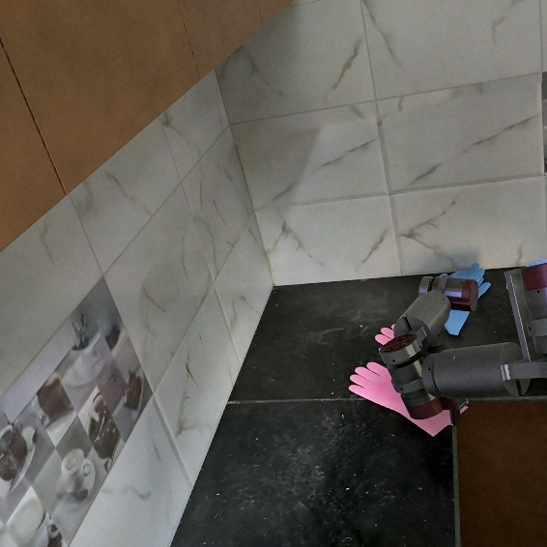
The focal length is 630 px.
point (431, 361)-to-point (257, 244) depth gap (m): 1.08
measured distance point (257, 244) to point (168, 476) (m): 0.92
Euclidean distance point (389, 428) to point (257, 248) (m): 0.82
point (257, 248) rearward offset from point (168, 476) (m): 0.72
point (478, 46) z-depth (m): 1.69
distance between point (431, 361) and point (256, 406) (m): 0.77
